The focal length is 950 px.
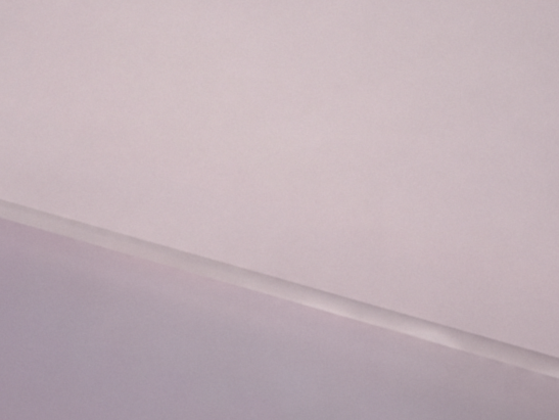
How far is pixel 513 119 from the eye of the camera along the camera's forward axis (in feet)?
1.067

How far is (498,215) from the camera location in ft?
0.993

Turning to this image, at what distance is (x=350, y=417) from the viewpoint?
0.276m

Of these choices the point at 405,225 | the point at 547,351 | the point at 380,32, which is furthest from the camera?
the point at 380,32

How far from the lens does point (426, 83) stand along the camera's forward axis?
334 mm

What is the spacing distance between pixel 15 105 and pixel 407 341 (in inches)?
6.10

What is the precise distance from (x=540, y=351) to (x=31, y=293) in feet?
0.511

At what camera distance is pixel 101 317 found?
293 millimetres

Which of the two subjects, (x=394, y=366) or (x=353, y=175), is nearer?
(x=394, y=366)

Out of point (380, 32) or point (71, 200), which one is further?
point (380, 32)

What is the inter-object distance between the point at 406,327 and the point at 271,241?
49 mm

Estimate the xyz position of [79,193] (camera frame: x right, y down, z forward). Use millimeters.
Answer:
(-65, -5, 304)

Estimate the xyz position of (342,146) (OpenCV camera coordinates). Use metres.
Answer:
(0.021, -0.021, 0.317)

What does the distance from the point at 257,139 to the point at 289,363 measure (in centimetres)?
7.8

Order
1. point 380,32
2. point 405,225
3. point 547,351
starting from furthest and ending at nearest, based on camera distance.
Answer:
point 380,32 > point 405,225 > point 547,351

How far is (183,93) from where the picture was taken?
1.081 ft

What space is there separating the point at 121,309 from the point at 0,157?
6.7cm

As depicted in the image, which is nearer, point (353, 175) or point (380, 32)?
point (353, 175)

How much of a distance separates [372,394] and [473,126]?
0.101 m

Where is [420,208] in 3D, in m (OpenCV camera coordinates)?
(0.045, 0.000, 0.304)

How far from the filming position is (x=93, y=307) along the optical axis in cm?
29.5

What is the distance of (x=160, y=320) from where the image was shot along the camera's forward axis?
0.293 meters

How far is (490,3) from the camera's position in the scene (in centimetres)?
35.7
